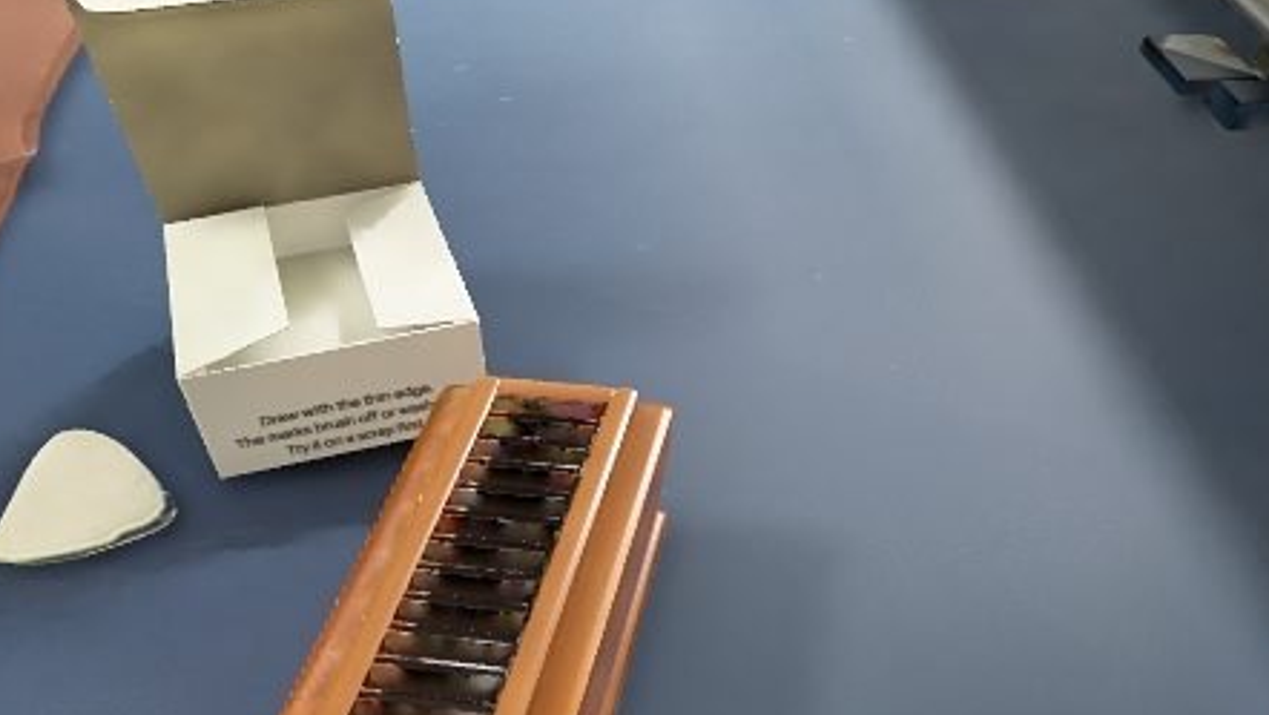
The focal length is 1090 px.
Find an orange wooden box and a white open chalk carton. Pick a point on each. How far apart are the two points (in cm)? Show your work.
Orange wooden box: pixel (411, 670), depth ~ 23.7 cm
White open chalk carton: pixel (248, 159), depth ~ 37.9 cm
Offset in the image plane ~ 18.2 cm
Depth offset = 37.9 - 23.7 = 14.2 cm
Straight-line distance = sqrt(offset in the image plane**2 + depth offset**2) = sqrt(18.2**2 + 14.2**2) = 23.1 cm
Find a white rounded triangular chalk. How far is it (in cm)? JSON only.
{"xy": [44, 521], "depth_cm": 34.2}
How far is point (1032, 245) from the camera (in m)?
0.48
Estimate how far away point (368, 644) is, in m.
0.24
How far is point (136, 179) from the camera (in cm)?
47.5
